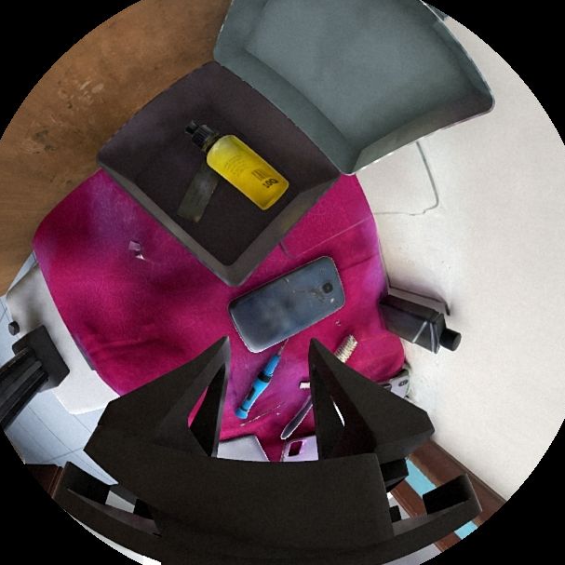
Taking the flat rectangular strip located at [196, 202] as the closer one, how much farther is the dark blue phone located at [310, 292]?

5.0 centimeters

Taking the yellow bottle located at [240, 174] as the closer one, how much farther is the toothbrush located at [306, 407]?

10.0 centimeters

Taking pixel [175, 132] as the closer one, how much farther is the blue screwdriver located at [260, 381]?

7.0 centimeters

